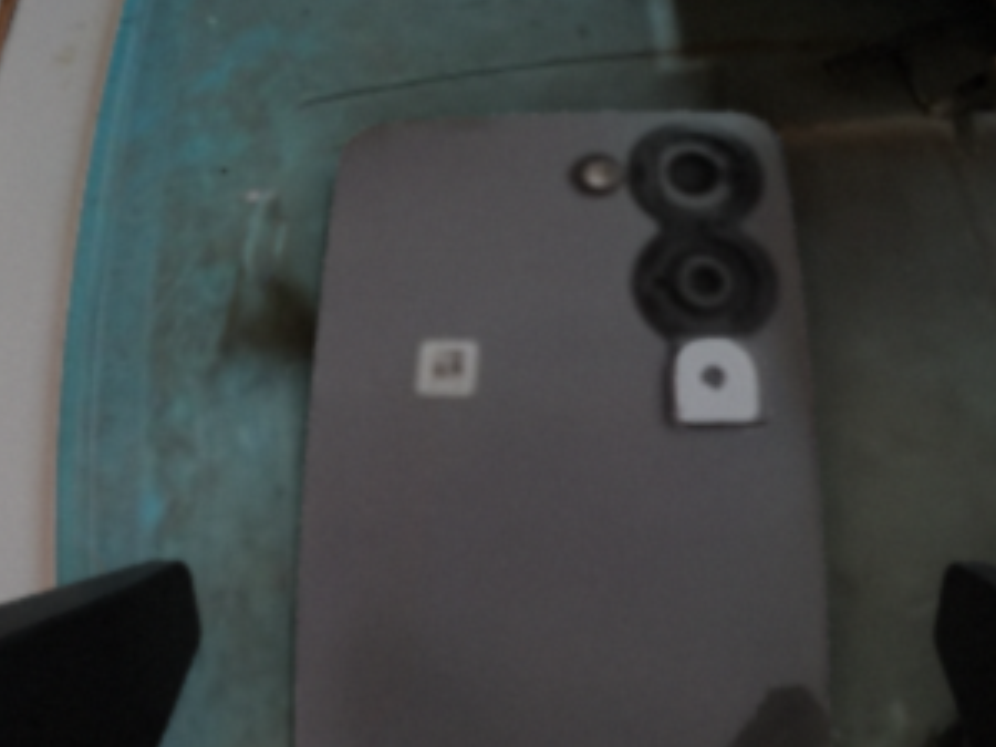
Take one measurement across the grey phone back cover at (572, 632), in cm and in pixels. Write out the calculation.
Actual size ≈ 7.3 cm
Opposite edges: (295, 632), (825, 632)
Size in the image = 825 - 295 = 530 px
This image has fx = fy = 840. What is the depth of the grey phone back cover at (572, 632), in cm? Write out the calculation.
Depth = focal length * actual size / size in the image = 840 * 7.3 / 530 = 11.6 cm
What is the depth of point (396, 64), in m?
0.139
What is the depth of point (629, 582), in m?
0.111
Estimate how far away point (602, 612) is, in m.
0.110
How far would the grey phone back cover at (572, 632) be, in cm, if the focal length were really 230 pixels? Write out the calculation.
Depth = focal length * actual size / size in the image = 230 * 7.3 / 530 = 3.2 cm
